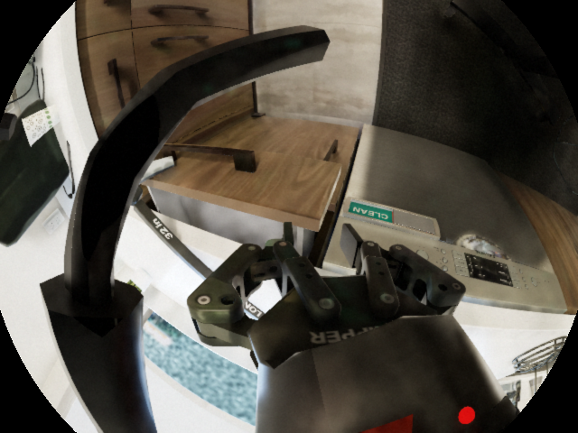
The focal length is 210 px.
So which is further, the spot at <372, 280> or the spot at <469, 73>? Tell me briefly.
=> That would be the spot at <469, 73>.
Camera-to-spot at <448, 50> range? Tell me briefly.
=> Approximately 0.471 m.
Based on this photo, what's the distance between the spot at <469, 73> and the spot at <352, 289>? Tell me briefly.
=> Somewhere around 1.033 m.
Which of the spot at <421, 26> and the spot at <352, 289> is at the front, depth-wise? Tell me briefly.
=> The spot at <352, 289>, it seems.
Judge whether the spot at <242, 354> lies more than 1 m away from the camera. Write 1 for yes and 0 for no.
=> 0
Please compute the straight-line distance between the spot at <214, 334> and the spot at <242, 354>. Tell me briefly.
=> Roughly 0.771 m.
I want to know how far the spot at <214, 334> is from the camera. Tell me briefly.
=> Its depth is about 0.075 m.
